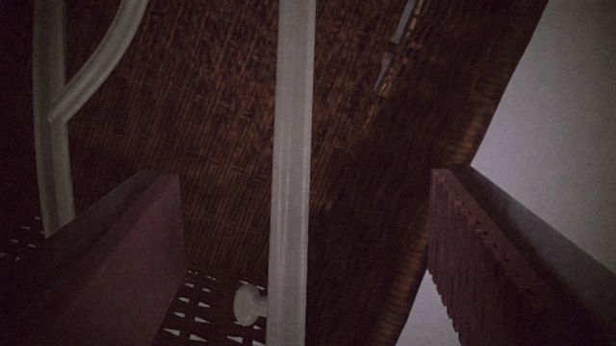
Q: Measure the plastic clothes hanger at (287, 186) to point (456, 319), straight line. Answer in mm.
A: 72 millimetres
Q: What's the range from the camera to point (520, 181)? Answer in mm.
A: 307 millimetres
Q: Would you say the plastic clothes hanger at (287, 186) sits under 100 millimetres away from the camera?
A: no
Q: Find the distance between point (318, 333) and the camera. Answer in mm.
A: 234 millimetres
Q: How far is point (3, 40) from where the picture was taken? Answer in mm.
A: 256 millimetres
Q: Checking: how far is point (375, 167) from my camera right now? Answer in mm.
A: 245 millimetres
